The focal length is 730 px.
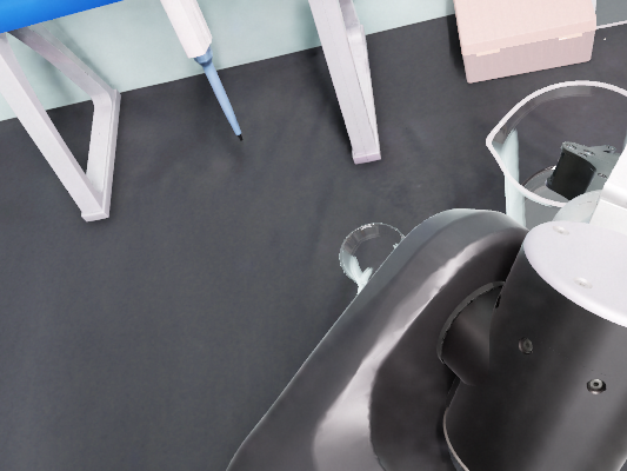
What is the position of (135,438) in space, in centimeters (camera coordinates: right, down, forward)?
(-15.1, 17.3, 61.3)

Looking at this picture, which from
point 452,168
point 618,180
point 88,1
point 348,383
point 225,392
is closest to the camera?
point 348,383

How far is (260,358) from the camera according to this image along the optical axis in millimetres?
619

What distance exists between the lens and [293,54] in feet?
2.551

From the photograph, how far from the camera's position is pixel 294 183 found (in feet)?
2.288

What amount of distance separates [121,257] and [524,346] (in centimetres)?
54.9

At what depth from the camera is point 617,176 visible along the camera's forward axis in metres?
0.268

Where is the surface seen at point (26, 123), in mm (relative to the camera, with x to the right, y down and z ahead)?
(-257, -101, 643)

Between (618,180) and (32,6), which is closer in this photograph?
(618,180)

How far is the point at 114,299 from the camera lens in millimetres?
686

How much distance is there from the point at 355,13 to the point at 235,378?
0.371 metres

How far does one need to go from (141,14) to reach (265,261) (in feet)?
0.935

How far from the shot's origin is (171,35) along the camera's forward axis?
2.473 ft

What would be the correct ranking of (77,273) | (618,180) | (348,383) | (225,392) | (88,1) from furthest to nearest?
(77,273) > (225,392) > (88,1) > (618,180) > (348,383)

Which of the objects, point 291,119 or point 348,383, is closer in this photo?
point 348,383

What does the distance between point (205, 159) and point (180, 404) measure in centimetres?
25.3

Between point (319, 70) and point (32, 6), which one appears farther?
point (319, 70)

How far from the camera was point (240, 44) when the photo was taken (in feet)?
2.529

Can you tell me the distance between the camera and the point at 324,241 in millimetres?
658

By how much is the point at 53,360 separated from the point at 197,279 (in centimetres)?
15.4

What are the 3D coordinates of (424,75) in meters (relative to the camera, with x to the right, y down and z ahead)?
(0.109, -0.157, 0.719)

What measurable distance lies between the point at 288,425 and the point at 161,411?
0.400 m

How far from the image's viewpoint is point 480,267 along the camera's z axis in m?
0.242
